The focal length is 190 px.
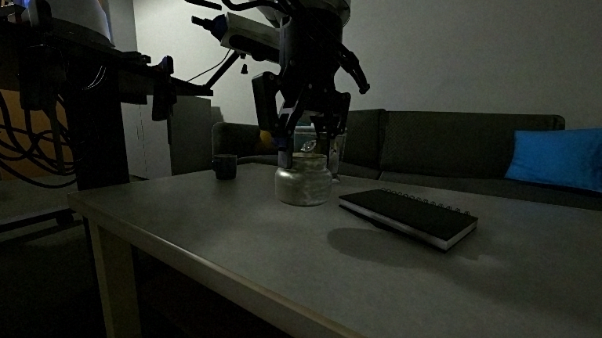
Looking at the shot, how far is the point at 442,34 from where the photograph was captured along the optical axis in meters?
1.18

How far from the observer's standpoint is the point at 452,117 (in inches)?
41.65

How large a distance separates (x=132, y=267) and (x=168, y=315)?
0.14 m

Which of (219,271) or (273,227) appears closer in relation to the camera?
(219,271)

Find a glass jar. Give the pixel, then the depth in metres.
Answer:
[304,178], 0.226 metres

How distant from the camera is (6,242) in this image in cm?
92.7

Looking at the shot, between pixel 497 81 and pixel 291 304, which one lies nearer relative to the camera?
pixel 291 304

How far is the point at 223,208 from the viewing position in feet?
1.14

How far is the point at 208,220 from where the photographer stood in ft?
0.98

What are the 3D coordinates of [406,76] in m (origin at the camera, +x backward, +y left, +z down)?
(-1.294, -0.708, -0.624)

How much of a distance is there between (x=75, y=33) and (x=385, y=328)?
892 millimetres

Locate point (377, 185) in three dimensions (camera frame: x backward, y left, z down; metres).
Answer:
(-0.562, -0.223, 0.049)

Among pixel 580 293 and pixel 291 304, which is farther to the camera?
pixel 580 293

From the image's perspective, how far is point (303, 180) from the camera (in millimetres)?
225

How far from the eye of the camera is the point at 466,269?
212mm

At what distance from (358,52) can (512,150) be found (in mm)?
1086

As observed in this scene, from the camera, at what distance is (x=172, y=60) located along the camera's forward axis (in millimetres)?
548

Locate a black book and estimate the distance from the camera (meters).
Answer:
(380,204), 0.340 meters

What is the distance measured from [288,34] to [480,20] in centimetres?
153.4
